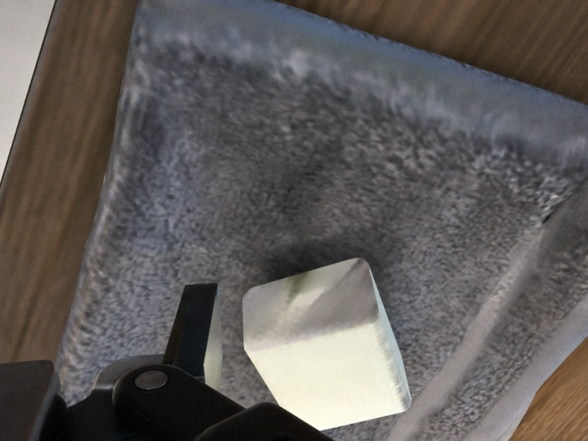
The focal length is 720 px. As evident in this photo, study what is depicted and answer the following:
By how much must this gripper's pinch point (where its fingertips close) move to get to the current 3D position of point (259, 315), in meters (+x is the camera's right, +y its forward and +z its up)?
(-0.035, 0.025, -0.008)

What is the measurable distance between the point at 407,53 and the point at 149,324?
11.4 cm

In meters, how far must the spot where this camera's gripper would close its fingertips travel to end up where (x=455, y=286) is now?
0.063

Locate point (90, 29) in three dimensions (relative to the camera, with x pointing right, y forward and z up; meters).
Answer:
(-0.056, 0.198, 0.053)

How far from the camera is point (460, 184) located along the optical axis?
0.202 metres

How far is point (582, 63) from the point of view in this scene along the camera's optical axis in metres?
0.212

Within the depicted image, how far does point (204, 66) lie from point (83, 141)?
58 millimetres

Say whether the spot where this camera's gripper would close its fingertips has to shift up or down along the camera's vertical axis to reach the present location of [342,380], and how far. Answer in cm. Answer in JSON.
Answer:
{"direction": "down", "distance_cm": 2.7}

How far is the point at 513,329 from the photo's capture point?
23.8 cm

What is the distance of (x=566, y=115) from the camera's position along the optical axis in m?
0.199

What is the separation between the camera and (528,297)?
23.1 cm

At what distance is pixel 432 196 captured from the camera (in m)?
0.205

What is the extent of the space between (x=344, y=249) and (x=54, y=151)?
9.3 centimetres

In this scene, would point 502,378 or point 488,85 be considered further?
point 502,378

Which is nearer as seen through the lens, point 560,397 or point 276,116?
point 276,116

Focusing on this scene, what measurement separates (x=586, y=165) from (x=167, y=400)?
145 millimetres

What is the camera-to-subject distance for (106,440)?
0.107 metres

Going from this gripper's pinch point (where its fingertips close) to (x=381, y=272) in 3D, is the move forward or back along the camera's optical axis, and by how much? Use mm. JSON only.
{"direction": "forward", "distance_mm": 48}

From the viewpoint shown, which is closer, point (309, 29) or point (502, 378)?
point (309, 29)

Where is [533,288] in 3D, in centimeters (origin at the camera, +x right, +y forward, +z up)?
(7.7, 22.9, -2.2)

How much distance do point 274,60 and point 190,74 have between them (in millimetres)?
21

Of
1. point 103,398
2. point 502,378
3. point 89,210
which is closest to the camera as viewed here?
point 103,398

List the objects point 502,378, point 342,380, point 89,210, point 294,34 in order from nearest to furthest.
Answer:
point 294,34, point 342,380, point 89,210, point 502,378

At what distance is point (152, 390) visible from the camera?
110 millimetres

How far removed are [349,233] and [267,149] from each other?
1.51 inches

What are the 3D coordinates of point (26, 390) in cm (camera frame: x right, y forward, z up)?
(-3.8, 10.2, -2.4)

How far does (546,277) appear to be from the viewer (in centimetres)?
22.5
